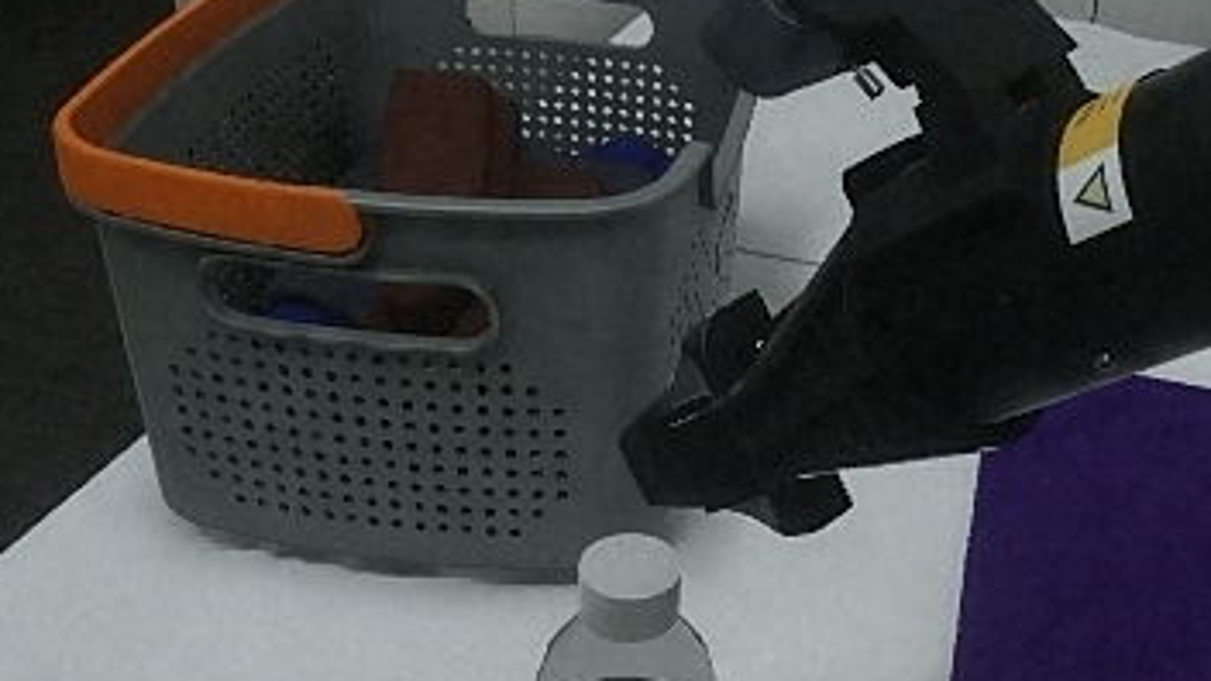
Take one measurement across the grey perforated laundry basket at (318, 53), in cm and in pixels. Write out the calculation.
Actual size ~ 29.4 cm
Edges: (68, 202), (732, 276)
Apparent size = sqrt((732 - 68)**2 + (276 - 202)**2) = 668 px
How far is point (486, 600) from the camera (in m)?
0.653
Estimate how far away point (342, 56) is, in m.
0.874
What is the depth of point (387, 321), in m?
0.643
